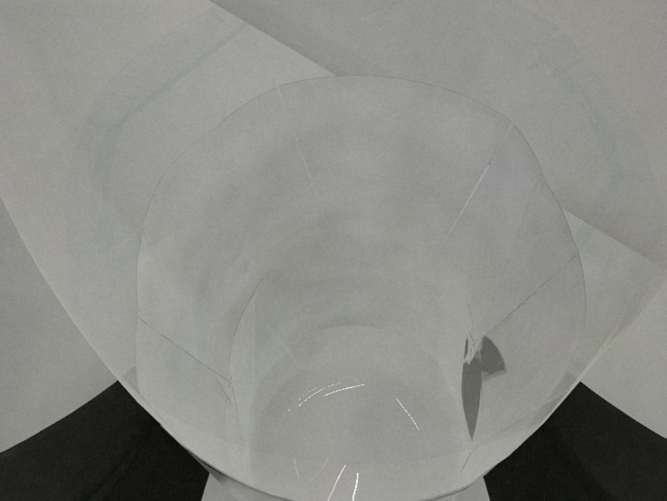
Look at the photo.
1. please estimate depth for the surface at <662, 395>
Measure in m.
0.248
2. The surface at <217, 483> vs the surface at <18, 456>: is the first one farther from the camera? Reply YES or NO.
YES
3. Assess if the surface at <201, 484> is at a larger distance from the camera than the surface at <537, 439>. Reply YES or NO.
YES
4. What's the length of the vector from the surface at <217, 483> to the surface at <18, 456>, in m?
0.125
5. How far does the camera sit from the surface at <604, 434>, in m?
0.072
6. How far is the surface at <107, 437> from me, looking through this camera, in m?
0.073
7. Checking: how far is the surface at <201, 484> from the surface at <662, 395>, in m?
0.224
